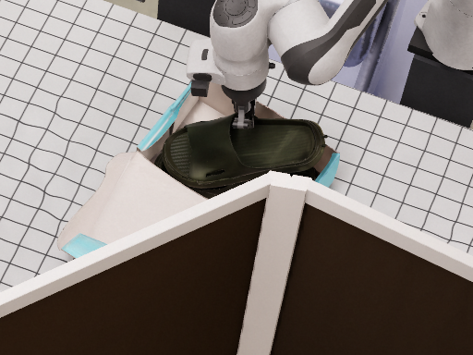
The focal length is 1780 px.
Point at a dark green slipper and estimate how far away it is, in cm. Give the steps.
Location: (281, 152)
Endpoints: (163, 161), (322, 132)
Apparent size = √((322 - 163)² + (161 - 132)²) = 162 px
Actual size ≈ 27.7 cm
Distance = focal length × actual size / apparent size = 1780 × 27.7 / 162 = 304.4 cm
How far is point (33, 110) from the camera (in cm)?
312.8
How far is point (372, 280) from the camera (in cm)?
206.1
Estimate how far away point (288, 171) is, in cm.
296.3
